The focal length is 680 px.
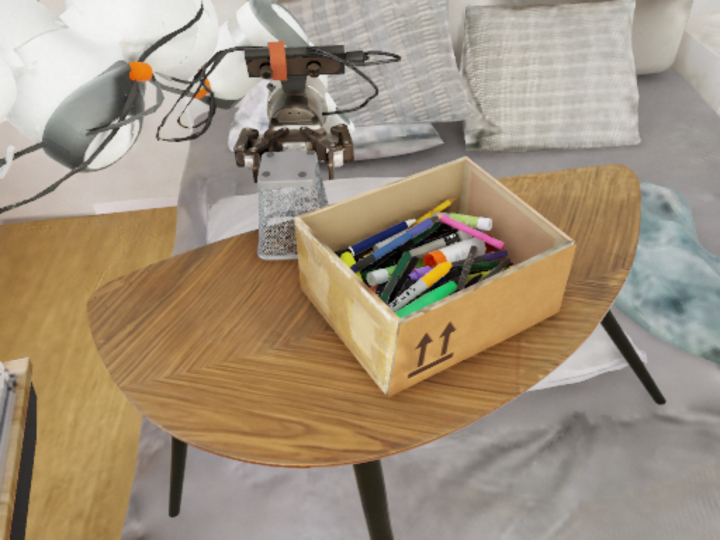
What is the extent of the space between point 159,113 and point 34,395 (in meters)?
1.653

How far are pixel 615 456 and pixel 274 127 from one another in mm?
825

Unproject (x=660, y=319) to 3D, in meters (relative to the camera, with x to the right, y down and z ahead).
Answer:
(0.625, 0.104, 1.413)

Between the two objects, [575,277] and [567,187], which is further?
[567,187]

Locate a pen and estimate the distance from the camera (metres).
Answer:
(387, 290), 0.722 metres

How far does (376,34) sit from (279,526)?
51.16 inches

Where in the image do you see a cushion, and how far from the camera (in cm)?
(523, 52), 195.7 cm

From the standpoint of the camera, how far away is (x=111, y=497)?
1775 mm

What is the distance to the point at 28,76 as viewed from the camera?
0.624 metres

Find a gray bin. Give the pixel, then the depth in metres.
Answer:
[273, 166], 0.828 metres

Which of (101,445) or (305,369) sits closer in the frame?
(305,369)

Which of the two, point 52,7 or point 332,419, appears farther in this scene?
point 52,7

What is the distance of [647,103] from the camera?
7.183 feet

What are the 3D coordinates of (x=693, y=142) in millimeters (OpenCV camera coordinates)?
(984, -375, 1999)

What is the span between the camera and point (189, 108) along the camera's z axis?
8.125ft

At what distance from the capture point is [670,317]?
1.406m

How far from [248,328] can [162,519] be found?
0.575 metres

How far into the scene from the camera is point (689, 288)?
1443mm

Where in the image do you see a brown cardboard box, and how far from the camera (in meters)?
(497, 297), 0.685 meters

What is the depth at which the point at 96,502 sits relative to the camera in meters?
1.764

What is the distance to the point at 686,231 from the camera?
153.4 cm
